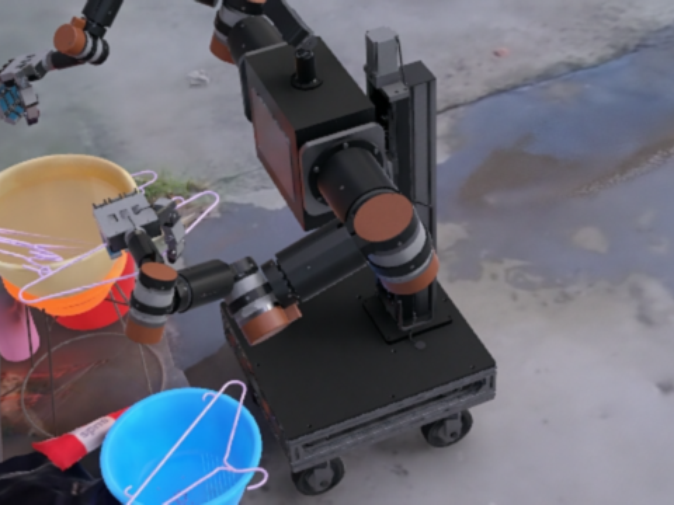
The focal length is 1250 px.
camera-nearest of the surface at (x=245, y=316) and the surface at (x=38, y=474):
The surface at (x=245, y=316)
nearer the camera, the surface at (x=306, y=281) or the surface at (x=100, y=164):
The surface at (x=306, y=281)
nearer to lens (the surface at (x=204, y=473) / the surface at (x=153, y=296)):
The surface at (x=153, y=296)
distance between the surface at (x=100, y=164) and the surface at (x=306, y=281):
2.4 ft
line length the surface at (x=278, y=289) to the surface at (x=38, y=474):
2.7 ft
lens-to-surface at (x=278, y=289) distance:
7.6 ft
